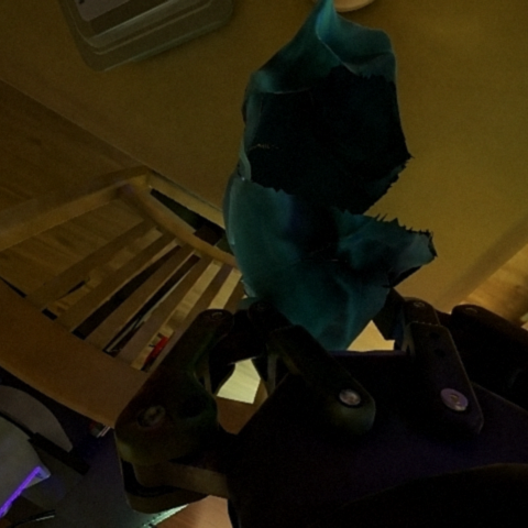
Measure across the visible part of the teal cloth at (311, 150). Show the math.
True size ≈ 13.7 cm
Edge pixels: (288, 41), (352, 341)
Size in pixels = √((352 − 288)² + (341 − 41)²) = 307 px
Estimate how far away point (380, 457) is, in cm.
6.0
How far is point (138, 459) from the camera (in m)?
0.064
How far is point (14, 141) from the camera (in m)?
1.142
